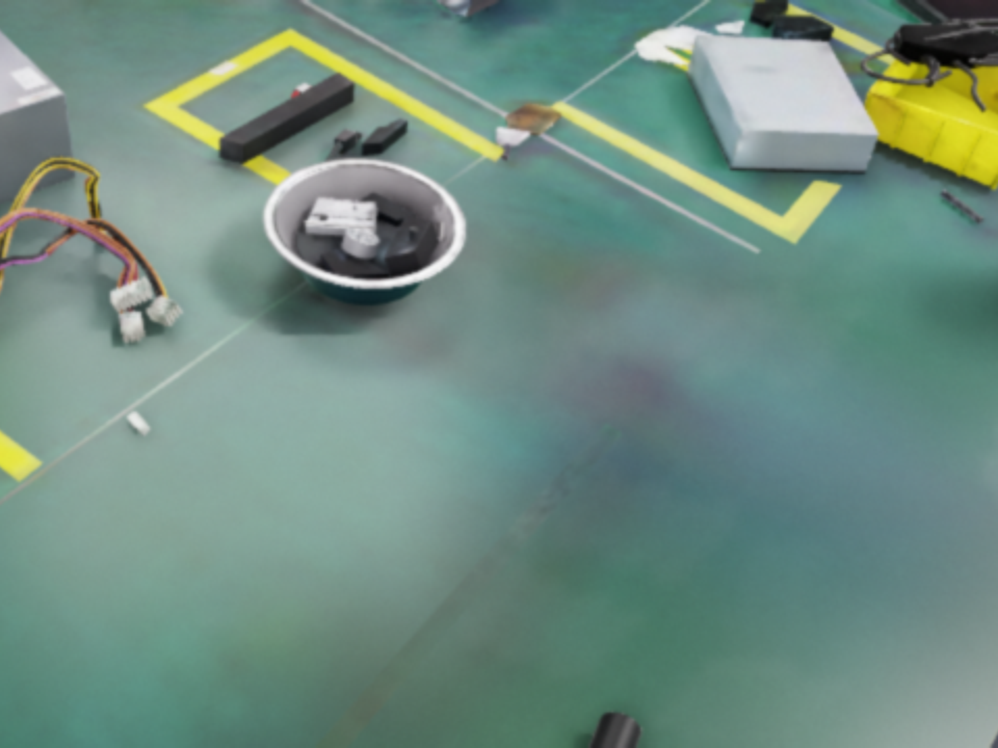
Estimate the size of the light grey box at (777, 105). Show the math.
True span ≈ 17.0 cm
Edge pixels: (698, 101), (866, 110)
Apparent span = √((866 − 698)² + (110 − 101)²) = 168 px
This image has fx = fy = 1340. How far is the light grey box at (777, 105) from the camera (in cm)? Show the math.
Depth = focal length × true span / apparent span = 1340 × 17.0 / 168 = 135.6 cm
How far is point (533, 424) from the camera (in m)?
1.04
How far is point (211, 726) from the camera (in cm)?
82.0
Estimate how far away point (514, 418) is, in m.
1.04
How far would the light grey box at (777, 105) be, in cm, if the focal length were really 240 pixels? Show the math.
Depth = focal length × true span / apparent span = 240 × 17.0 / 168 = 24.3 cm
